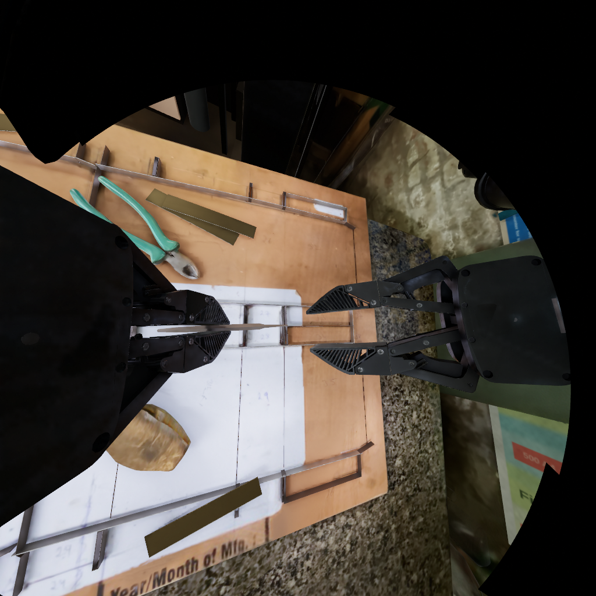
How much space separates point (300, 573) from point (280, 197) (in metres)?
0.607

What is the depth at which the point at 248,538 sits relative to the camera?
0.236 m

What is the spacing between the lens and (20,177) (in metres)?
0.043

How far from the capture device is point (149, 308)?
0.112 metres

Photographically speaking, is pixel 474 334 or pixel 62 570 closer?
pixel 474 334

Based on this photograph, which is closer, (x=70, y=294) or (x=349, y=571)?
(x=70, y=294)

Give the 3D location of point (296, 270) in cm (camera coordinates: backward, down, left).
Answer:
(-32.2, -4.9, 0.3)

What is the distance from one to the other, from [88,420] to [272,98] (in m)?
0.615

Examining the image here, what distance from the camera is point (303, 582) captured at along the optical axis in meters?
0.262

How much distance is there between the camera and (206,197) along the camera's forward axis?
0.943 feet

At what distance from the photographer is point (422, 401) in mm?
392

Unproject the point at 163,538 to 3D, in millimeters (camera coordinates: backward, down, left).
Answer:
(-206, 281, 158)

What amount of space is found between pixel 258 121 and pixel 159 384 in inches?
24.48

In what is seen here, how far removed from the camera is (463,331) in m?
0.125

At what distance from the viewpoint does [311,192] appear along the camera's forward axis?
361mm

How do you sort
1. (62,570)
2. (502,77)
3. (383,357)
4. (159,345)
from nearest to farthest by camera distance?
(502,77)
(159,345)
(383,357)
(62,570)

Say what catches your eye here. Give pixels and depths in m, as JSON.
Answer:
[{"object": "olive brown strip", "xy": [178, 527], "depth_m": 0.211}, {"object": "green handled pliers", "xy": [169, 245], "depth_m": 0.243}]

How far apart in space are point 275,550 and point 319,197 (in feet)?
1.943
